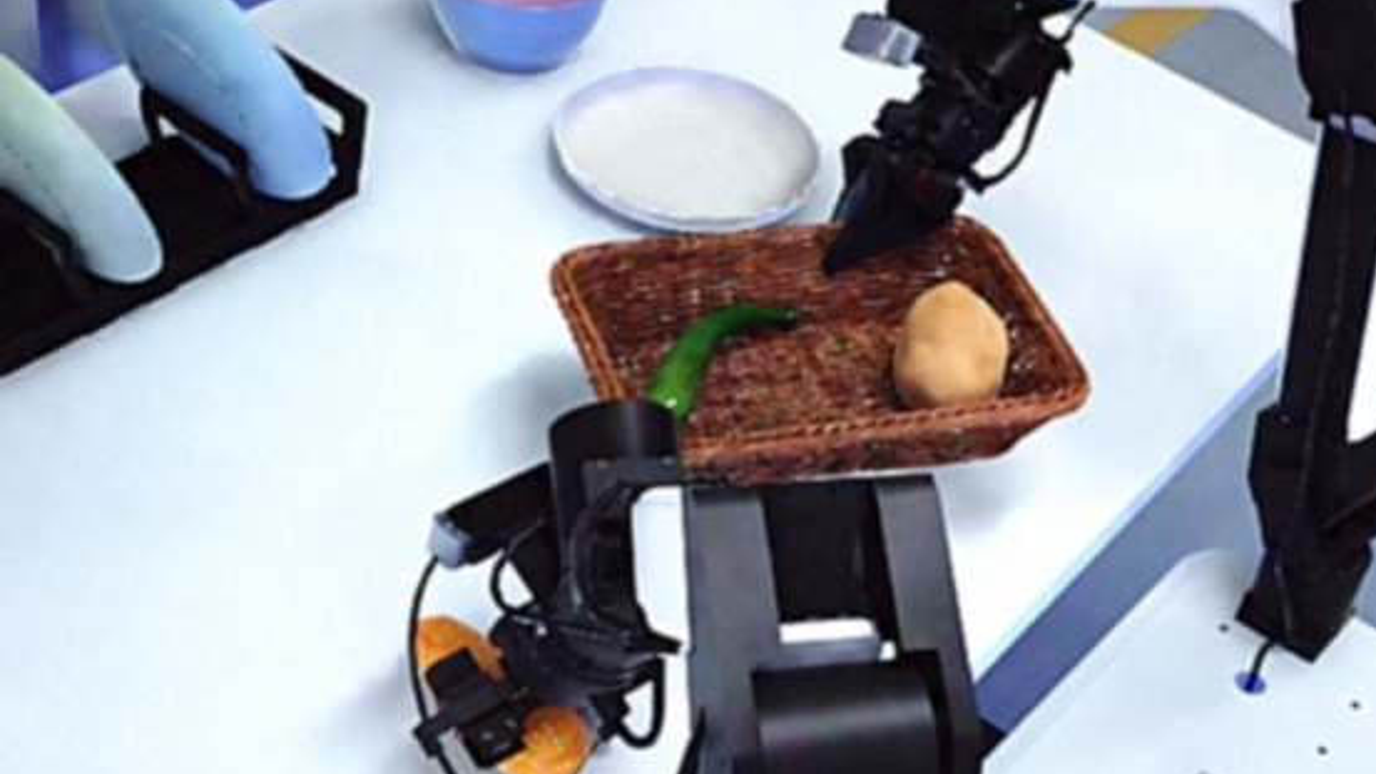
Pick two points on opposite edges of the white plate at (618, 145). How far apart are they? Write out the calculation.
Actual size ≈ 19.1 cm
Opposite edges: (557, 148), (820, 148)
Apparent size = 820 − 557 = 263 px
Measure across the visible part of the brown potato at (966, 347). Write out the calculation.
Actual size ≈ 6.5 cm
Opposite edges: (895, 347), (1007, 347)
Apparent size = 1007 − 895 = 112 px
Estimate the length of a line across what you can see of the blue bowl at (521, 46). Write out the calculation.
Actual size ≈ 11.8 cm
Opposite edges: (435, 10), (596, 22)
Apparent size = √((596 − 435)² + (22 − 10)²) = 161 px
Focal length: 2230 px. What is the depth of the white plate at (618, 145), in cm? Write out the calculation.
Distance = focal length × actual size / apparent size = 2230 × 19.1 / 263 = 162.0 cm
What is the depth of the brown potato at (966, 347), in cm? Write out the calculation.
Distance = focal length × actual size / apparent size = 2230 × 6.5 / 112 = 129.4 cm
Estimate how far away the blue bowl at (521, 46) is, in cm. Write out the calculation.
Distance = focal length × actual size / apparent size = 2230 × 11.8 / 161 = 163.4 cm
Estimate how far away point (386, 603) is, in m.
1.254
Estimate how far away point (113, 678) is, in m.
1.183
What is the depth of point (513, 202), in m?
1.553
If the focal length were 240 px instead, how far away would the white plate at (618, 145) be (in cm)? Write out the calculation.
Distance = focal length × actual size / apparent size = 240 × 19.1 / 263 = 17.4 cm
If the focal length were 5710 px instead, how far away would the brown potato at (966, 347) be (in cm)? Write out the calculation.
Distance = focal length × actual size / apparent size = 5710 × 6.5 / 112 = 331.4 cm
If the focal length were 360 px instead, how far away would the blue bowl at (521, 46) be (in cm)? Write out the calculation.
Distance = focal length × actual size / apparent size = 360 × 11.8 / 161 = 26.4 cm
